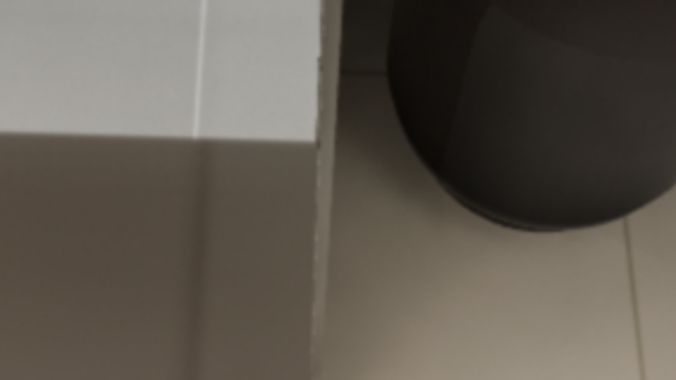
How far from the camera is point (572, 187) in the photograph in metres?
1.01

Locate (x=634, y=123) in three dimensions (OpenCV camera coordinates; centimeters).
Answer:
(25.2, -5.8, 90.4)

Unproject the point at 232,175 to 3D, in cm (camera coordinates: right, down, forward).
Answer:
(-5.4, -0.7, 56.8)

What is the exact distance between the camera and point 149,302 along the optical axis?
2.388 ft

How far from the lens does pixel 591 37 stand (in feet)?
2.77

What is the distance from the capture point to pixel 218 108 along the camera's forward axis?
0.51 meters

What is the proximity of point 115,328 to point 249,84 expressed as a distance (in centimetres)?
33.7

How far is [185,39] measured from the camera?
18.20 inches

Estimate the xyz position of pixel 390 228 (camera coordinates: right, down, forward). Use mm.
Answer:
(58, 42, 1189)

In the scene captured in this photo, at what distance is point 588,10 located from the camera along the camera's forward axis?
843 millimetres

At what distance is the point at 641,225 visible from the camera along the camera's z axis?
120.1cm

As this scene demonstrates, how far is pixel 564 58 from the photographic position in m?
0.85

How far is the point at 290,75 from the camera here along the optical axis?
48.5 cm

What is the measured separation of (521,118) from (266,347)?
30.5 cm

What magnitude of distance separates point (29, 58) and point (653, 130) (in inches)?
23.59
